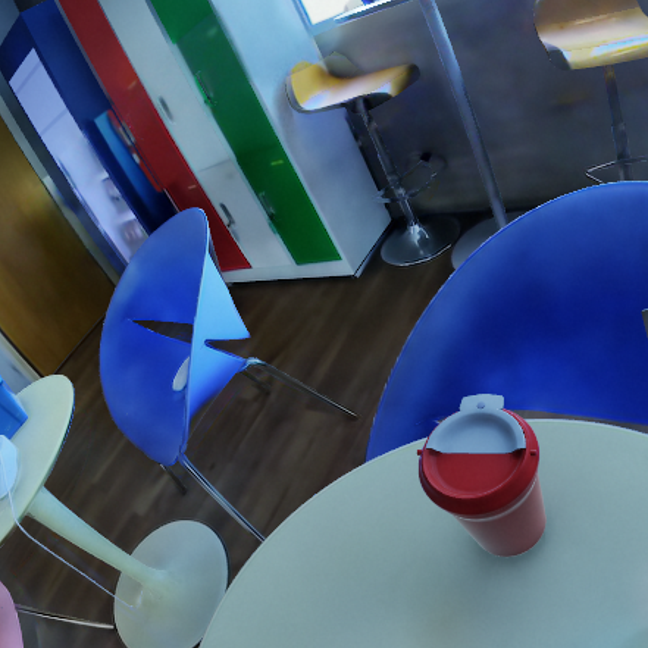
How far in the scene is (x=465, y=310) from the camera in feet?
2.092

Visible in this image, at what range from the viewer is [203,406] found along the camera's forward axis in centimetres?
111.5

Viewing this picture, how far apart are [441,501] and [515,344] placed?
414 mm

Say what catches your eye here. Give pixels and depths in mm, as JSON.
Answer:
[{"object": "blue chair", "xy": [146, 397], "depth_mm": 1418}]

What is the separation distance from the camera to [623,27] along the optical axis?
1.087 m

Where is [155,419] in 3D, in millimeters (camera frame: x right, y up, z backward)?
(-487, -267, -1338)

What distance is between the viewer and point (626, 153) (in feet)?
4.355

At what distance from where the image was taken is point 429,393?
65.4 cm

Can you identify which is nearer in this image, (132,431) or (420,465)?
(420,465)

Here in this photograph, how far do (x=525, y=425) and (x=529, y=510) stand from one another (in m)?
0.068

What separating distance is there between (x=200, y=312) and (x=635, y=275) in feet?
2.785

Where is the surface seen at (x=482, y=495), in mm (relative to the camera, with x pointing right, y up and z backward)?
(99, -112, -292)

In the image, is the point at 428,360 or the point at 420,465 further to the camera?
the point at 428,360

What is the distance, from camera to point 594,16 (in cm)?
120.3

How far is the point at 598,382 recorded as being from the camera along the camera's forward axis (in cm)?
63.9

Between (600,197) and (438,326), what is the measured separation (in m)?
0.275

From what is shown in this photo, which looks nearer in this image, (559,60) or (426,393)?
(426,393)

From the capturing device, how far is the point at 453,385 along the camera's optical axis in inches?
26.18
